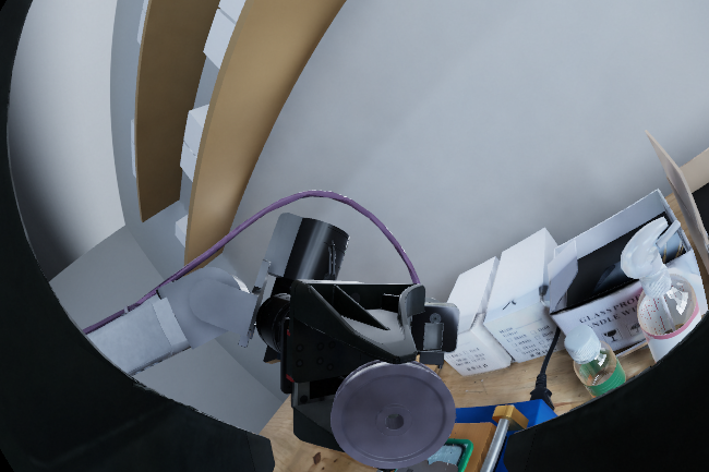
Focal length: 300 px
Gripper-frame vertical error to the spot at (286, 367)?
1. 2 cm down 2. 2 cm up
1
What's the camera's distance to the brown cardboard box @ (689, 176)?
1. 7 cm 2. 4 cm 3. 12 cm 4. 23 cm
4
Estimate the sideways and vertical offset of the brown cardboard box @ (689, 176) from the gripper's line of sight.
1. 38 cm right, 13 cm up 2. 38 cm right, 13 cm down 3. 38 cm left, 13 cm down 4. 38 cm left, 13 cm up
1
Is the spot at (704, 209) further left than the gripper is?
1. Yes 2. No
2
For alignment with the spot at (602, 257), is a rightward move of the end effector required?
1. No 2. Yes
2
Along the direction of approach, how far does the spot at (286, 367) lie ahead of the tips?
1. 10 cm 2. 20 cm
1
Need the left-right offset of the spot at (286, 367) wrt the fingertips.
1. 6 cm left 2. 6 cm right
1
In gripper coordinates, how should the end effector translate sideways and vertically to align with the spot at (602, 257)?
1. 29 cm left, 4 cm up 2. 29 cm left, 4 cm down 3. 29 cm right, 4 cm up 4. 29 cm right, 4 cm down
3
